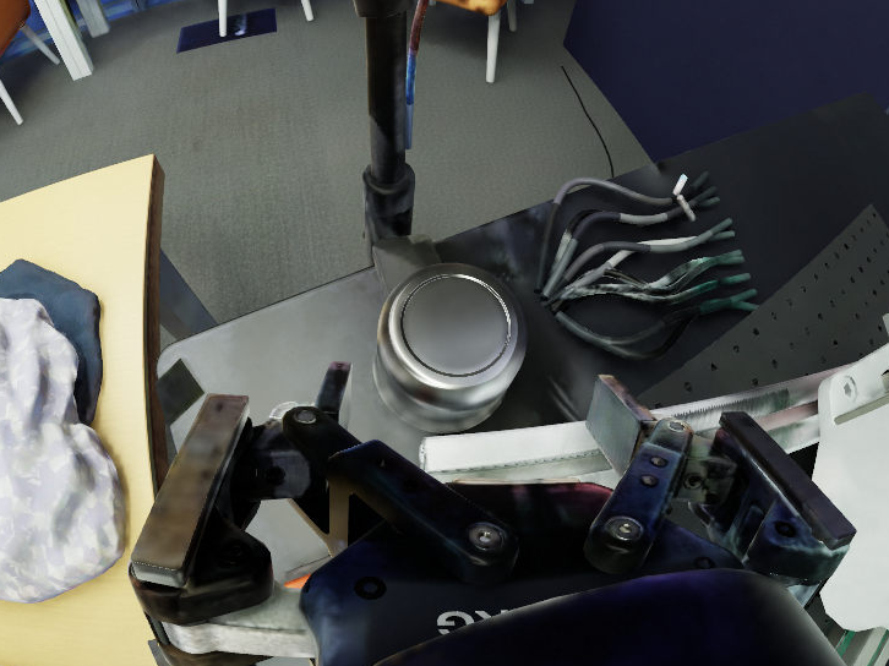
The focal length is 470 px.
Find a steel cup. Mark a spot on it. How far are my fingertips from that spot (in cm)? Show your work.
Where the fingertips would meet: at (471, 379), depth ≈ 17.1 cm
Steel cup: at (451, 331), depth ≈ 20.0 cm
Forward = object depth - fingertip depth = 20.0 - 17.1 = 2.9 cm
Right of the fingertips ≈ -0.4 cm
Down from the fingertips ≈ -1.5 cm
Distance = √(forward² + right² + down²) = √(2.9² + (-0.4)² + (-1.5)²) = 3.3 cm
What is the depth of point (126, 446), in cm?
31.1
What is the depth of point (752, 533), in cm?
8.6
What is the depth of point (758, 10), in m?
0.819
